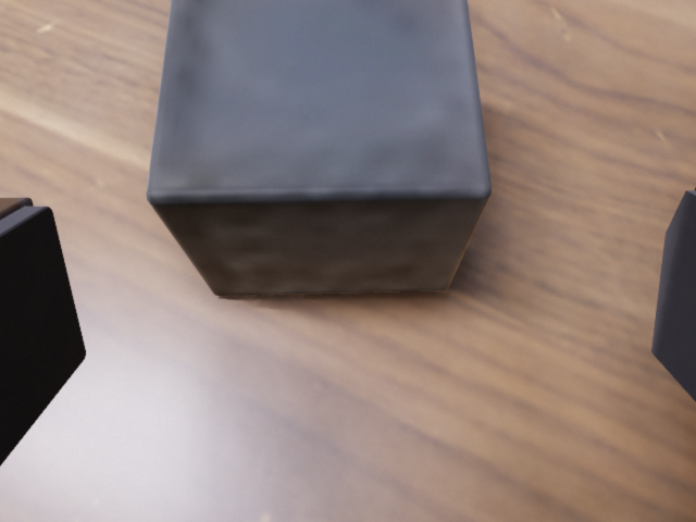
* **depth at the spot at (139, 361) (centimetres):** 12.8
* **the spot at (543, 407) z distance from camera (centimetres):** 12.3
* **more distant: the spot at (236, 28) or the spot at (440, 353):** spot at (440, 353)
* **the spot at (69, 479) camera distance (centimetres):** 11.9
* **farthest of the spot at (497, 289) and the spot at (52, 396):** spot at (497, 289)
